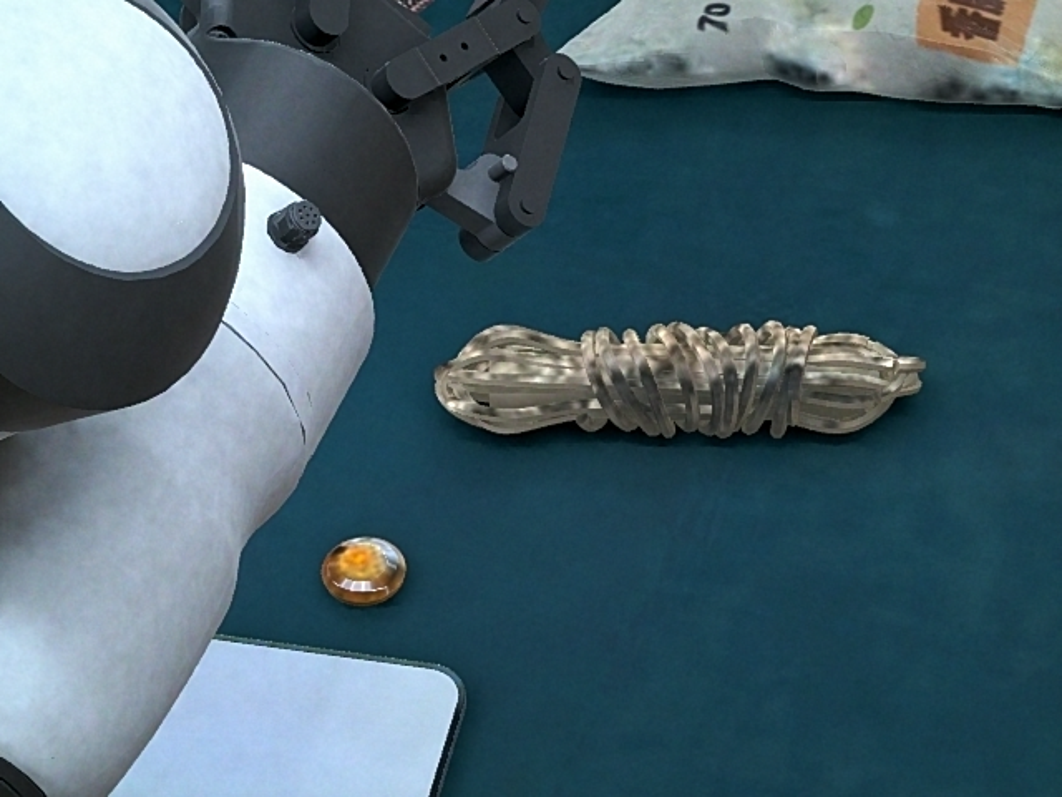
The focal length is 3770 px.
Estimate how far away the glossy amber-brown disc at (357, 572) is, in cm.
131.7
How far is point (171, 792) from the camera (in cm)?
128.0
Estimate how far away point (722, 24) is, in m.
1.491
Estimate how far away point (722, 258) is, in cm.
144.7
